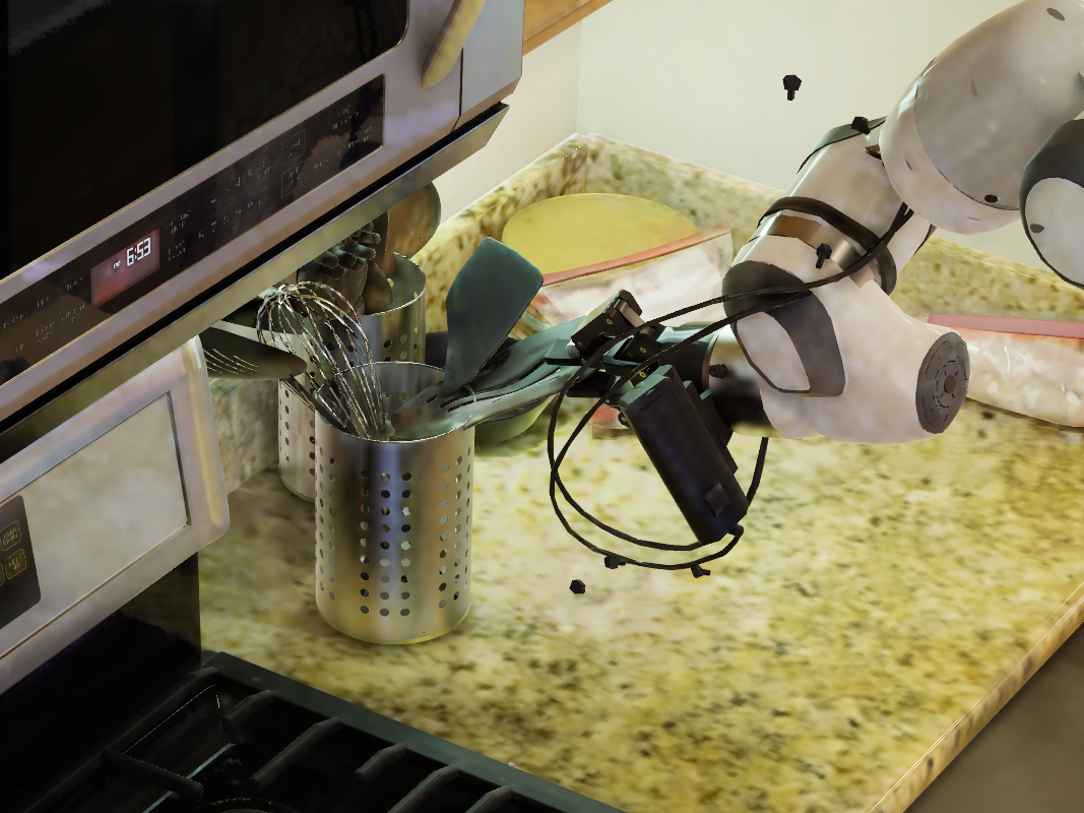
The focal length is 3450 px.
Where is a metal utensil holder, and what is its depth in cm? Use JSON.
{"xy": [430, 461], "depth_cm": 255.9}
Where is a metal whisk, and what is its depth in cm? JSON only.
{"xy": [283, 294], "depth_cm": 255.7}
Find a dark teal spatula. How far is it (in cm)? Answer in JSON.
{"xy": [474, 308], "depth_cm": 263.7}
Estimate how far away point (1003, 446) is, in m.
2.920
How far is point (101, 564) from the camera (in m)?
2.421
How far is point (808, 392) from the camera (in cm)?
231.5
